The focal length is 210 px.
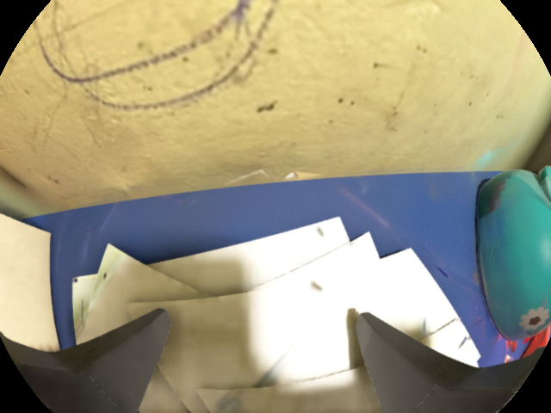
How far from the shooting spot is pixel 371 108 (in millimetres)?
96

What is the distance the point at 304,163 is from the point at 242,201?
0.05 m

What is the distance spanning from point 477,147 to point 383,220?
0.14m

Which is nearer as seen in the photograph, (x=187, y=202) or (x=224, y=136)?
(x=224, y=136)

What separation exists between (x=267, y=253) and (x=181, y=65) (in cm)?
10.1

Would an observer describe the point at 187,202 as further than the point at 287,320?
Yes

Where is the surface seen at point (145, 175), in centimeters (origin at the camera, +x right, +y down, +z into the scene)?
(-8.9, -2.1, 12.4)

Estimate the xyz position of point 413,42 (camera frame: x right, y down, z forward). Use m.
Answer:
(0.061, -0.072, 0.058)

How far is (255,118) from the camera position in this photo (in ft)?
0.32

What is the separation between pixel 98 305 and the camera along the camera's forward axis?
0.301 ft

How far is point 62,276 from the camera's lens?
10.2 centimetres

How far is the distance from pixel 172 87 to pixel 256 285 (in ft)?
0.34

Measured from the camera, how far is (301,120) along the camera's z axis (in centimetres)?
10.2

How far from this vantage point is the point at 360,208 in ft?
0.42

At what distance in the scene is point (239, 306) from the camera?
9.3 cm

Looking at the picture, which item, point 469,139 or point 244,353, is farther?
point 469,139

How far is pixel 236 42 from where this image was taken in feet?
0.20
